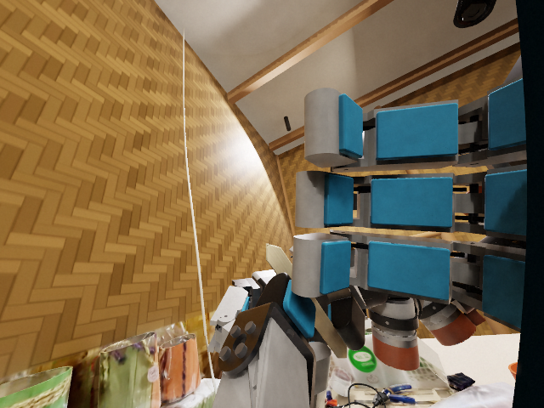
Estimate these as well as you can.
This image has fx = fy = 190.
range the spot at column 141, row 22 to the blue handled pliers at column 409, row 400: 168.7 cm
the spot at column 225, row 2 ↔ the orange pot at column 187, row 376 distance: 159.5 cm
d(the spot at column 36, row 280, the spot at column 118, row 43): 80.2 cm
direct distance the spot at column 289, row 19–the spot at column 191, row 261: 144.5 cm
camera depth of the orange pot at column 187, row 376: 41.4 cm
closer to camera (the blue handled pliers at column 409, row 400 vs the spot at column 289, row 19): The blue handled pliers at column 409, row 400
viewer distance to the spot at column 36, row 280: 34.6 cm
